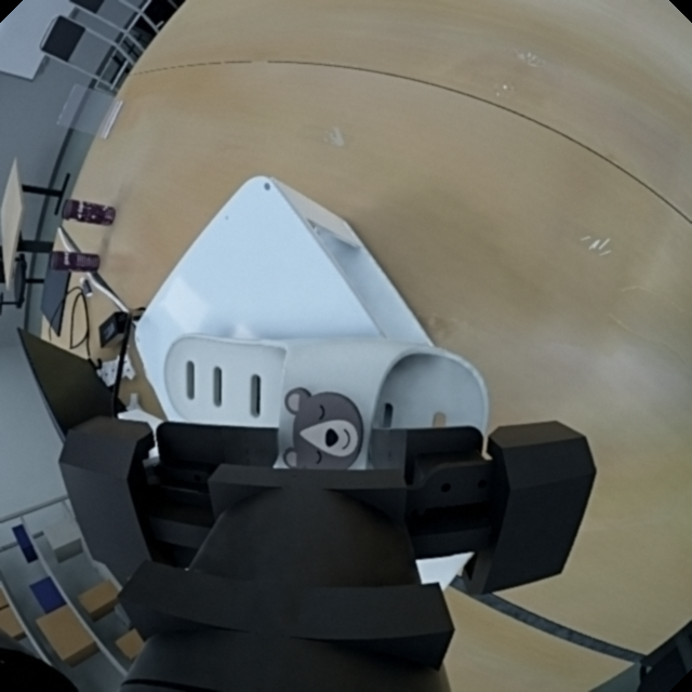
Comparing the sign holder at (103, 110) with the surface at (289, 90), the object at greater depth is the sign holder at (103, 110).
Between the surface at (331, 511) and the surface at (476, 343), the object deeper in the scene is the surface at (476, 343).
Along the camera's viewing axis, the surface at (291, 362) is 16.6 cm out.
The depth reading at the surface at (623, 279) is 25.2 cm.
